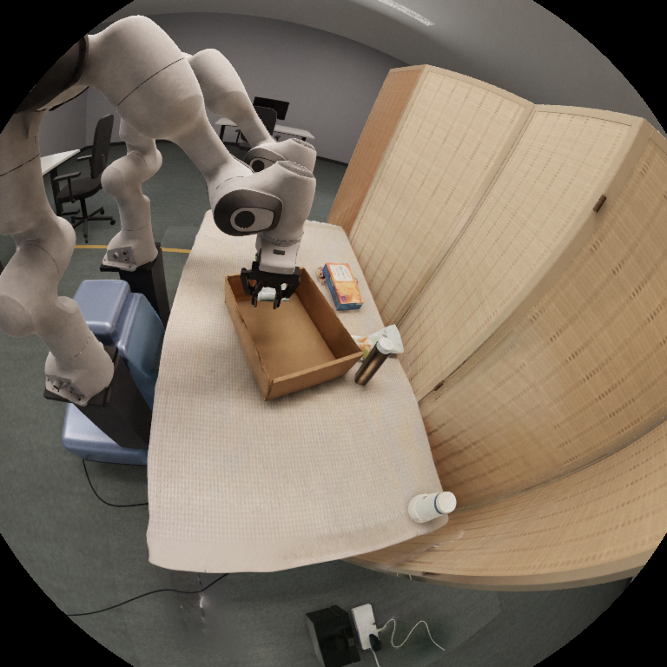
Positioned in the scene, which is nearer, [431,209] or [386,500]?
[386,500]

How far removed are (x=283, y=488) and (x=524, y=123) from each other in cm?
127.0

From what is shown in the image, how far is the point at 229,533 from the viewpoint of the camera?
0.405 m

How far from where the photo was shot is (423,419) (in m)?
0.817

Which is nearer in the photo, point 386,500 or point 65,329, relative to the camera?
point 65,329

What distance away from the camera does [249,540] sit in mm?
409

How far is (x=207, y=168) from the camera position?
1.235 feet

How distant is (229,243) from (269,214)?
2.312 ft

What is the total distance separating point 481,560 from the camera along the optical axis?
337mm

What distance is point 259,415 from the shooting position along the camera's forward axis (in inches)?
23.69

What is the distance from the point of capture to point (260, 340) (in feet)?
2.426

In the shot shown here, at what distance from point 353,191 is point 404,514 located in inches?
57.51

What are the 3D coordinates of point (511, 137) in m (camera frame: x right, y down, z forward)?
(0.599, -0.660, 0.588)

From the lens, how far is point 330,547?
44.6cm

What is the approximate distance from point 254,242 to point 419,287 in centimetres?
72.9

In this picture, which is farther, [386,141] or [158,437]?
[386,141]

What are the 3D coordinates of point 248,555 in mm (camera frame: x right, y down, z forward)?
(-169, 444, 387)
